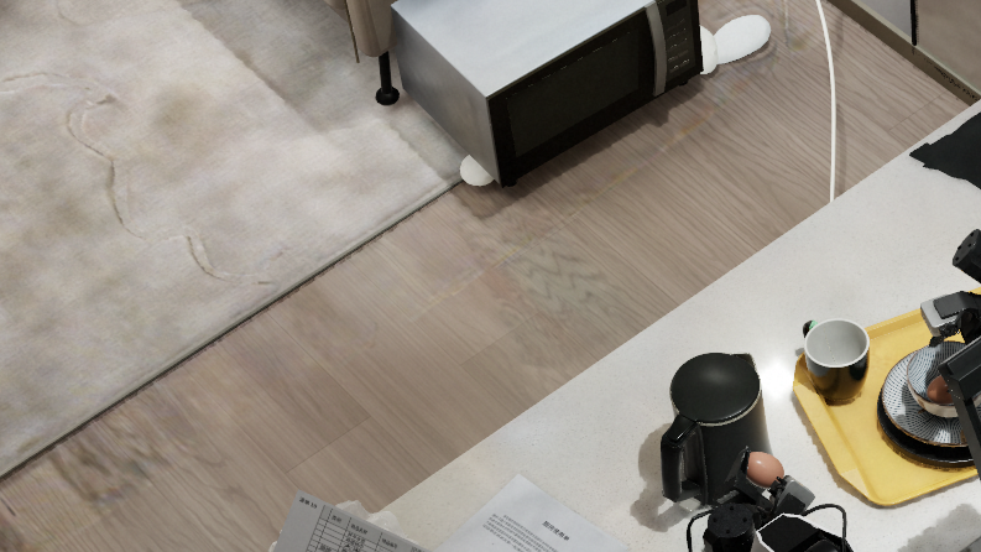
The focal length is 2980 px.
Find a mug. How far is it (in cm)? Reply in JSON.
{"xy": [834, 383], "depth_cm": 412.4}
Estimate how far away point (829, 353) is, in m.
4.196
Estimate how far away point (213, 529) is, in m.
5.246
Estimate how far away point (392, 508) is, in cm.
415.8
